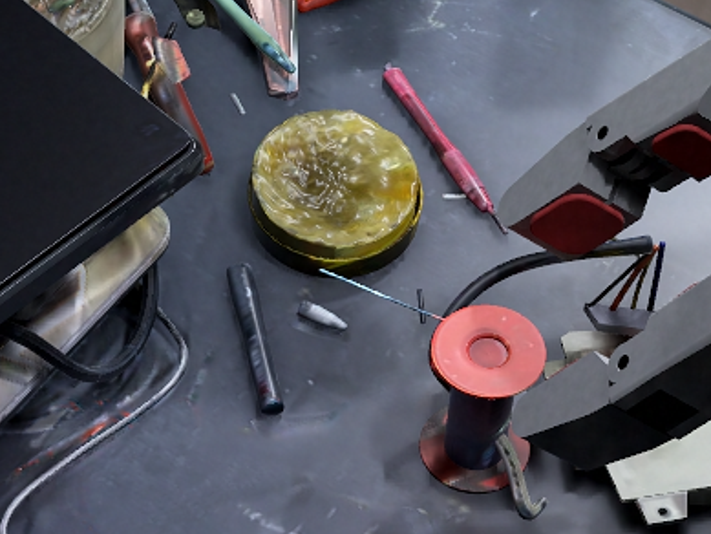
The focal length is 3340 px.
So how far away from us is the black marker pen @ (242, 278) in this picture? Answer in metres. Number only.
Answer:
1.37
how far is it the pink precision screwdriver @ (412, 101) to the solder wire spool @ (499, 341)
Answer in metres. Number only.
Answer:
0.18
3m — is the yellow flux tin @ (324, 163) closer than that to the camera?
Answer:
yes
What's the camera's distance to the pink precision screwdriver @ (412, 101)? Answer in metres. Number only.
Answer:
1.44
